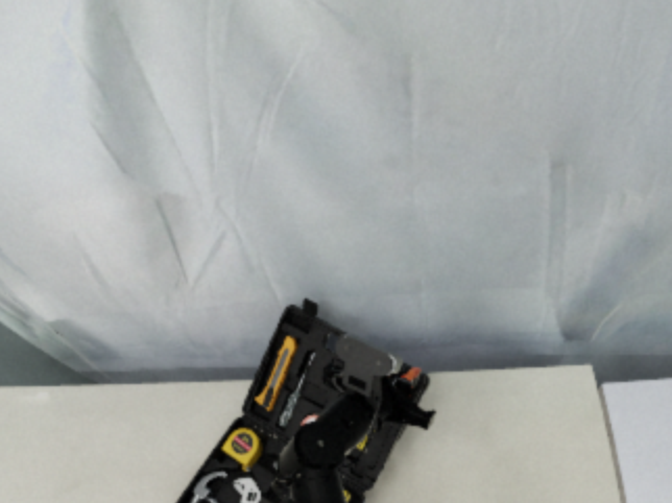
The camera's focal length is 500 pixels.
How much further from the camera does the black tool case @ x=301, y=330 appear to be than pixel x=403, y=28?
Compared with pixel x=403, y=28, the black tool case @ x=301, y=330 is farther from the lens by 13.6in.
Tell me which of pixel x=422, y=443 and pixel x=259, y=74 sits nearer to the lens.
Depth-wise, of pixel x=422, y=443 and pixel x=259, y=74, the nearer is pixel x=259, y=74.
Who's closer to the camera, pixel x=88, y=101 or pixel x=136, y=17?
In the comparison between pixel x=88, y=101 and pixel x=136, y=17, the closer to the camera is pixel x=136, y=17.
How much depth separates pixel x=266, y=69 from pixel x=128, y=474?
With pixel x=266, y=69 set to zero depth, pixel x=128, y=474 sits at 11.1in.
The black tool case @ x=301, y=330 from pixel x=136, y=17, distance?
The distance separating the black tool case @ x=301, y=330 and pixel x=136, y=17 is roughly 20.9in.
